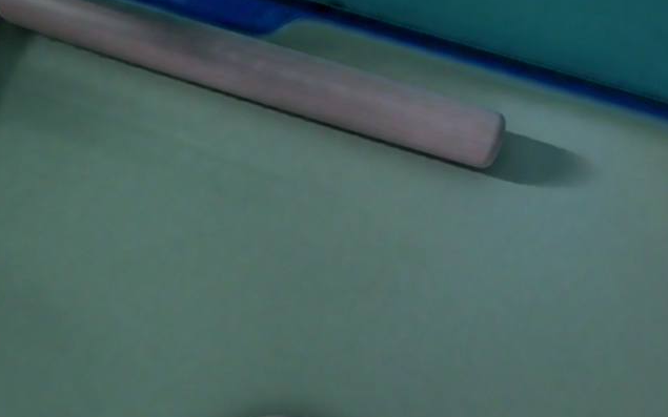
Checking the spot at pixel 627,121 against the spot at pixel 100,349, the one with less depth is the spot at pixel 100,349.
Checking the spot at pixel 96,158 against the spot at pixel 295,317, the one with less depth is the spot at pixel 295,317.
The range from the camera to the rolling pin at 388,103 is 21.6 centimetres.
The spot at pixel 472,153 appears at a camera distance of 21.5 centimetres.
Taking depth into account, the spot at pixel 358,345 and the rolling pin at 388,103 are 9.6 centimetres apart.
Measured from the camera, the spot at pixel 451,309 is 20.0 centimetres away.
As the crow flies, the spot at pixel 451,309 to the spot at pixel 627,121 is 13.2 centimetres.
